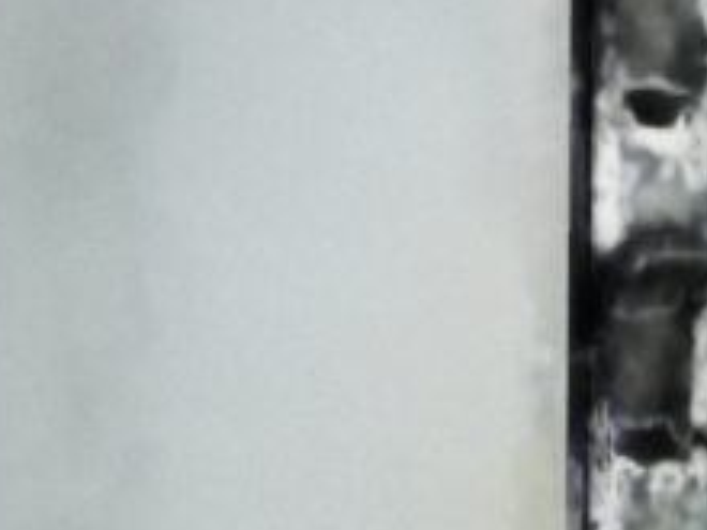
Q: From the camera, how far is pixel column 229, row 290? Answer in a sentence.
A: That's 10.6 cm.
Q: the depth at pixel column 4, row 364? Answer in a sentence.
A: That's 10.5 cm.
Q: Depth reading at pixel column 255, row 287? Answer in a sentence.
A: That's 10.7 cm.
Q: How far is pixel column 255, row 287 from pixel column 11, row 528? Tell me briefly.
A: Roughly 2.0 cm.
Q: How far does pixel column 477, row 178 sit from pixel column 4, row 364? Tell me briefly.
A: approx 2.9 cm
